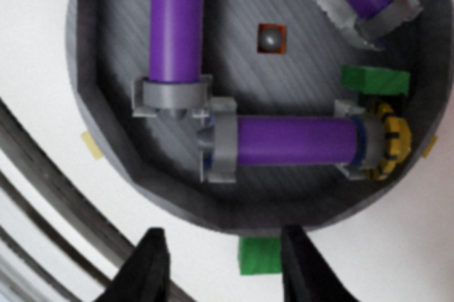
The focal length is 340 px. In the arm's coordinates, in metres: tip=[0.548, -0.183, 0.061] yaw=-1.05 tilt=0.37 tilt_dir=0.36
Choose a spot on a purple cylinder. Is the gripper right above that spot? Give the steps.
Purple cylinder: at (173, 58)
Spot straight below the gripper: (217, 185)
Error right in the image ≈ -0.016 m
Error up in the image ≈ 0.055 m
Image right, in the arm's axes = (cos(yaw), sin(yaw)) = (cos(-1.05), sin(-1.05)) = (0.498, -0.867)
Image up, in the arm's axes = (-sin(yaw), cos(yaw)) = (0.867, 0.498)
Move = error right × image right + error up × image up = -0.016 × (0.498, -0.867) + 0.055 × (0.867, 0.498) = (0.040, 0.041) m
New position = tip + move = (0.548, -0.183) + (0.040, 0.041) = (0.588, -0.142) m
Distance to move = √(0.040² + 0.041²) = 0.057 m
Lined up (within 0.02 m)? 0.057 ≥ 0.02, so no
